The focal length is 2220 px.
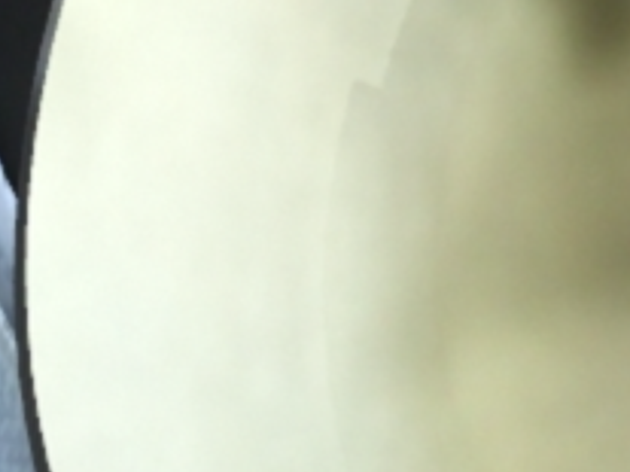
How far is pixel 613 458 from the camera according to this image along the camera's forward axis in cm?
36.4

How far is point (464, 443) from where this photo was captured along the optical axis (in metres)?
0.39

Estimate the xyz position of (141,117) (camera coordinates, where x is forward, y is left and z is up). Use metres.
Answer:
(0.398, 0.031, 0.021)

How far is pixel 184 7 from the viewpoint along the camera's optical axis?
40.6cm

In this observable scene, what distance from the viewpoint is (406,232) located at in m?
0.41

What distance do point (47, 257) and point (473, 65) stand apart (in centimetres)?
9.1

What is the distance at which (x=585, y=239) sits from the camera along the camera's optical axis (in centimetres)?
38.3

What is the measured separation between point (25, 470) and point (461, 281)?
0.363 ft

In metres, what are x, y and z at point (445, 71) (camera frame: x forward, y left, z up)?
(0.419, -0.025, 0.031)

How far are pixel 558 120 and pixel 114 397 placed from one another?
3.68 inches

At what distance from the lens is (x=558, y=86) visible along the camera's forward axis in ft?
1.31

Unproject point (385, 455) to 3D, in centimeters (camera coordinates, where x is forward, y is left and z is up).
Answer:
(39.2, -1.2, -3.8)

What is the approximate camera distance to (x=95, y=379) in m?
0.37

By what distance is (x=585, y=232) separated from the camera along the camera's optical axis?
1.259 ft

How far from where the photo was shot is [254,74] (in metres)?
0.41
